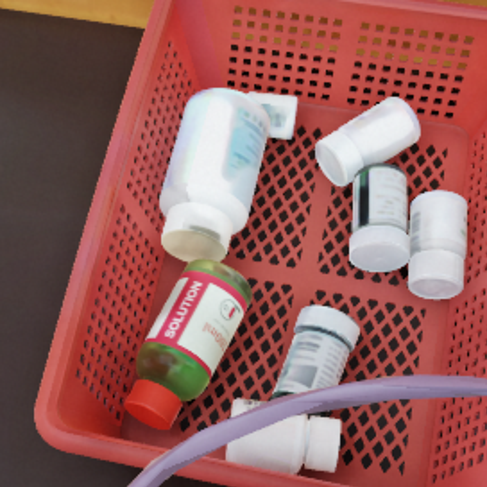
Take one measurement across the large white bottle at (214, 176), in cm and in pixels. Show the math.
Actual span ≈ 5.1 cm
Opposite edges: (168, 165), (256, 187)
Apparent span = √((256 − 168)² + (187 − 165)²) = 91 px
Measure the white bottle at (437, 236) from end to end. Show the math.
Actual span ≈ 6.1 cm
Opposite edges: (437, 189), (437, 299)
Apparent span = 299 − 189 = 110 px
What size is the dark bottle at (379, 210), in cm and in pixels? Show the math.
Actual span ≈ 6.1 cm
Opposite edges: (379, 163), (379, 271)
Apparent span = 271 − 163 = 108 px
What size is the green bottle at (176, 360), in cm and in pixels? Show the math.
Actual span ≈ 9.5 cm
Opposite edges: (144, 422), (227, 265)
Apparent span = √((227 − 144)² + (422 − 265)²) = 178 px
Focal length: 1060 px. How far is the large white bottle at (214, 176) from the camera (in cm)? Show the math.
Distance = focal length × actual span ÷ apparent span = 1060 × 5.1 ÷ 91 = 59.4 cm
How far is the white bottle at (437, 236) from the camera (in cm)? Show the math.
Distance = focal length × actual span ÷ apparent span = 1060 × 6.1 ÷ 110 = 58.8 cm
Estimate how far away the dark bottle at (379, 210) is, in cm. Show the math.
Distance = focal length × actual span ÷ apparent span = 1060 × 6.1 ÷ 108 = 59.9 cm
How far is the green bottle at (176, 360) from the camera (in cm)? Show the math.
Distance = focal length × actual span ÷ apparent span = 1060 × 9.5 ÷ 178 = 56.6 cm
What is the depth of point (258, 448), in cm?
53.4
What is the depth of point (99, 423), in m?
0.551
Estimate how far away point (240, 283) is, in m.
0.570
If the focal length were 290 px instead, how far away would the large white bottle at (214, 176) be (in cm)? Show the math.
Distance = focal length × actual span ÷ apparent span = 290 × 5.1 ÷ 91 = 16.3 cm
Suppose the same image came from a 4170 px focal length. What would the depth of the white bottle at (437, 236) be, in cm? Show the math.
Distance = focal length × actual span ÷ apparent span = 4170 × 6.1 ÷ 110 = 231.2 cm
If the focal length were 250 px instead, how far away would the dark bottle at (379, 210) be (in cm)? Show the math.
Distance = focal length × actual span ÷ apparent span = 250 × 6.1 ÷ 108 = 14.1 cm
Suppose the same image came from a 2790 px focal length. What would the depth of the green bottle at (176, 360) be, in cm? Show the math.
Distance = focal length × actual span ÷ apparent span = 2790 × 9.5 ÷ 178 = 148.9 cm
